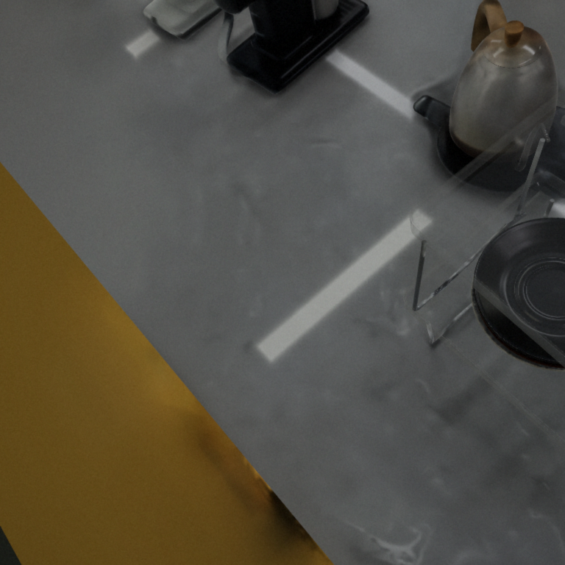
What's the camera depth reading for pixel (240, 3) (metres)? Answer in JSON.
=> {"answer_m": 0.865}
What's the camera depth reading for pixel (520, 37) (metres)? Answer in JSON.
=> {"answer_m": 0.703}
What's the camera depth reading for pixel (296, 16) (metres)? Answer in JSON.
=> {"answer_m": 0.964}
